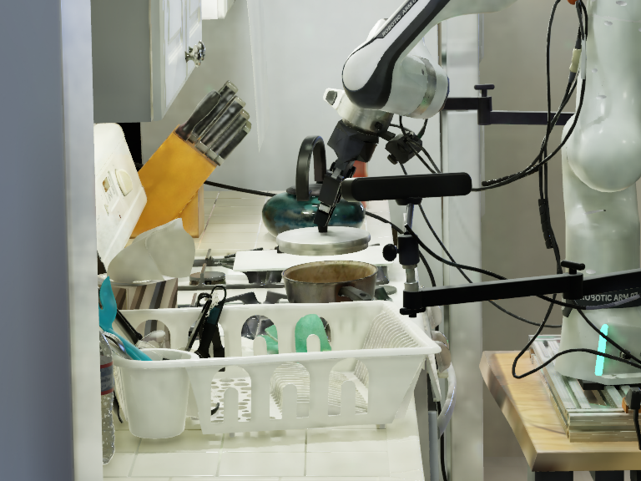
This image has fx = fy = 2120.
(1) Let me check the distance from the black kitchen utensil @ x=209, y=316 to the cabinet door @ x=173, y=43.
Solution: 0.51 meters
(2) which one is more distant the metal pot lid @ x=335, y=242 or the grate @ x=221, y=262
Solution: the grate
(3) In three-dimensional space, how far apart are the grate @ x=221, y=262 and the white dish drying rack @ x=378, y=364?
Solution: 1.16 meters
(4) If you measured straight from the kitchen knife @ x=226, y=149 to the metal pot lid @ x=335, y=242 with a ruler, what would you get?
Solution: 0.89 meters
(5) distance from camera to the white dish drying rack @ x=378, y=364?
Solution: 2.85 meters
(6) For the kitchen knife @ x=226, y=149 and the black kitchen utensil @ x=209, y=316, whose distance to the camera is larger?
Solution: the kitchen knife
